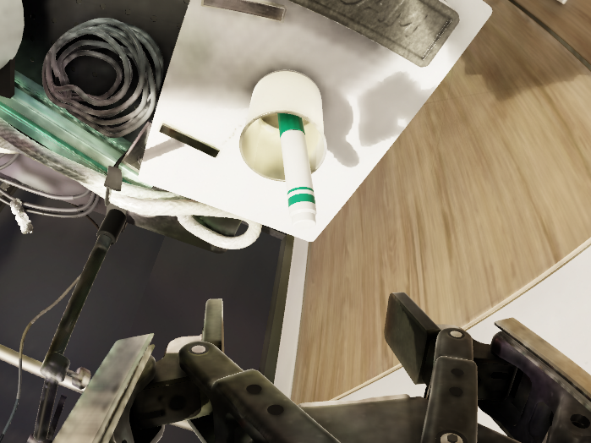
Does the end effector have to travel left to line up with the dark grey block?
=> nope
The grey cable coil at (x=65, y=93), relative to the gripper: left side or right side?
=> left
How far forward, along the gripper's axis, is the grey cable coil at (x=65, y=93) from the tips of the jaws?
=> 0.255 meters
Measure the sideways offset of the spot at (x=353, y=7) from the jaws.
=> right by 0.048 meters
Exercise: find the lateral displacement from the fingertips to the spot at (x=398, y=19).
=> right by 0.078 meters
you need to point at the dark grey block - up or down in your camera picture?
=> up
